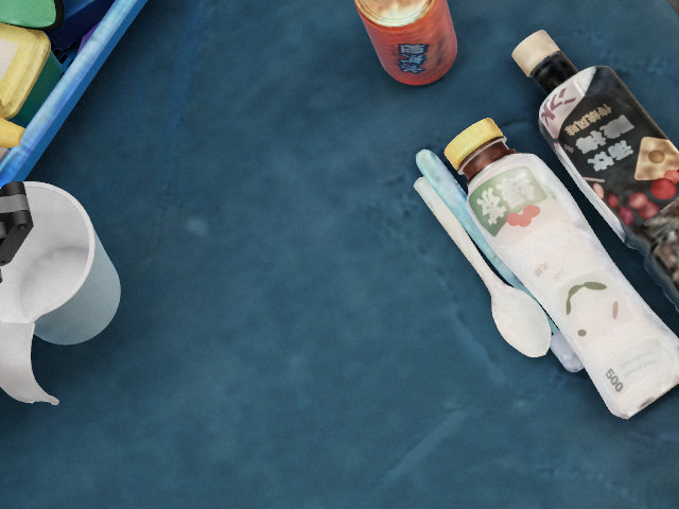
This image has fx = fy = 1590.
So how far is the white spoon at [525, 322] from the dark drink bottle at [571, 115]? 5.7 inches
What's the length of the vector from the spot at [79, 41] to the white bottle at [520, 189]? 13.5 inches
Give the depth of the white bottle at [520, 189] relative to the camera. 40.6 inches
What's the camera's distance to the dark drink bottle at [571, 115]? 41.0 inches
